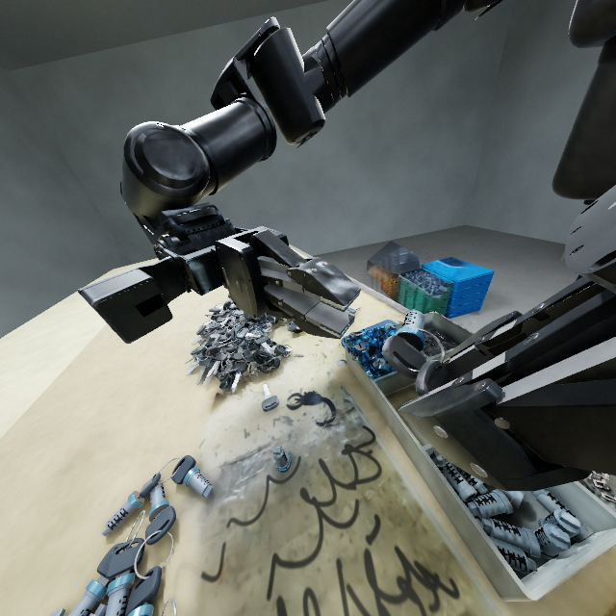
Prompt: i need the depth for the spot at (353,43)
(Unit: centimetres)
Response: 28.5 cm

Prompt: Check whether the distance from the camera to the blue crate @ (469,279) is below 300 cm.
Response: yes

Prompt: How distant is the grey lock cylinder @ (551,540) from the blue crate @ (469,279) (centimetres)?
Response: 168.1 cm

